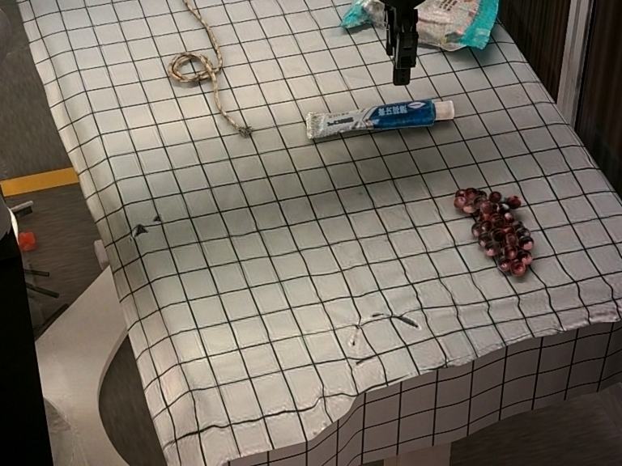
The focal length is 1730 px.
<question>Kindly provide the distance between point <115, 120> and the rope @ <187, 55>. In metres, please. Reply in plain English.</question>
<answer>About 0.16 m apart.</answer>
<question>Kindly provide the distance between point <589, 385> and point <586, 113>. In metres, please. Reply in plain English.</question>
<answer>About 0.61 m apart.</answer>
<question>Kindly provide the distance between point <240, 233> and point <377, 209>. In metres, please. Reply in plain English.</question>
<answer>About 0.18 m apart.</answer>
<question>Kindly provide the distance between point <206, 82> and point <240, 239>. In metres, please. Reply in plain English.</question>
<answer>About 0.32 m apart.</answer>
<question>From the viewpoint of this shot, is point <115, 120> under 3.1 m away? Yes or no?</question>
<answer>Yes.</answer>
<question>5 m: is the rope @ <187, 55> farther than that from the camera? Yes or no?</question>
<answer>No.</answer>
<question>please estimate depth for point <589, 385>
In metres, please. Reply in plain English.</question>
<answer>Roughly 2.14 m from the viewpoint.</answer>
